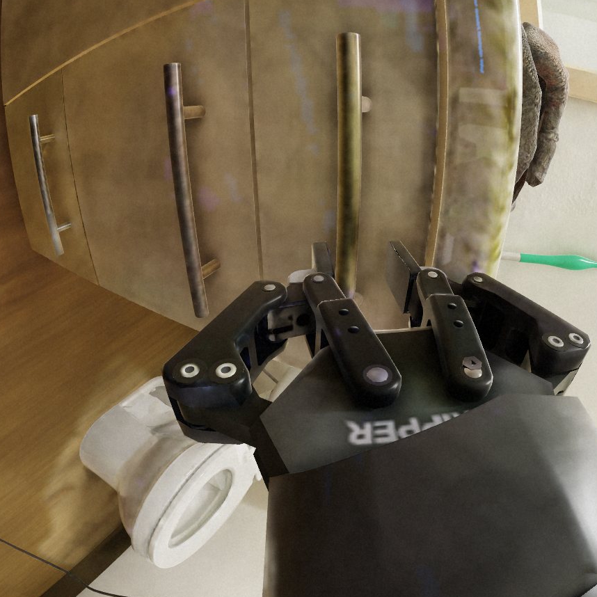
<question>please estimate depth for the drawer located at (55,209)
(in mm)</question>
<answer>Approximately 394mm.</answer>
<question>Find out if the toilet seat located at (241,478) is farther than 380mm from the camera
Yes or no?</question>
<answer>yes</answer>
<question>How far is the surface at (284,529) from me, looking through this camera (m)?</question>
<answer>The surface at (284,529) sits about 0.048m away.</answer>
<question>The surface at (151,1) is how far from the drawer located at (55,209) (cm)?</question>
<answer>The distance is about 34.8cm.</answer>
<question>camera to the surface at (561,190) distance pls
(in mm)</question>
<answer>Depth: 518mm.</answer>
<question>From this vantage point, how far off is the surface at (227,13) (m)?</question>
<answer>That's 0.160m.</answer>
